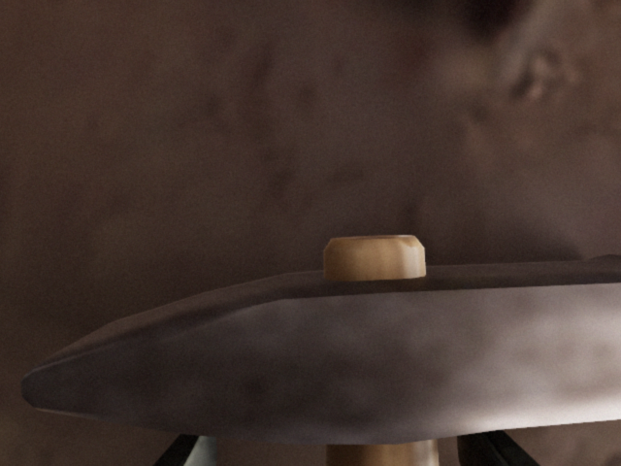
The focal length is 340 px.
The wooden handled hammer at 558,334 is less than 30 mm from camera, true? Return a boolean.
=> False
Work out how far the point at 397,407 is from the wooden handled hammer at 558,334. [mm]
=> The distance is about 36 mm.
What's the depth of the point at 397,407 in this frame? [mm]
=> Depth: 66 mm.
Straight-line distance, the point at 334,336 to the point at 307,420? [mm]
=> 18 mm or so.
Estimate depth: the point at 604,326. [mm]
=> It's 69 mm away.
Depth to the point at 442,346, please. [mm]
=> Somewhere near 67 mm.
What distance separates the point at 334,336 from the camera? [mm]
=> I'd say 66 mm.
